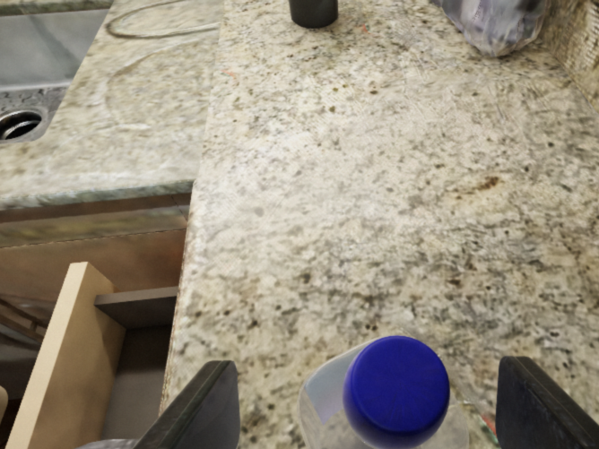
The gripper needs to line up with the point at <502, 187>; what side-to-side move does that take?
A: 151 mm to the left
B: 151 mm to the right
B

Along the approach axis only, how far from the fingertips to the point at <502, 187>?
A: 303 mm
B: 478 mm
A

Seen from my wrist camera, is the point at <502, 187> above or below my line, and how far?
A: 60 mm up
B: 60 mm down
A

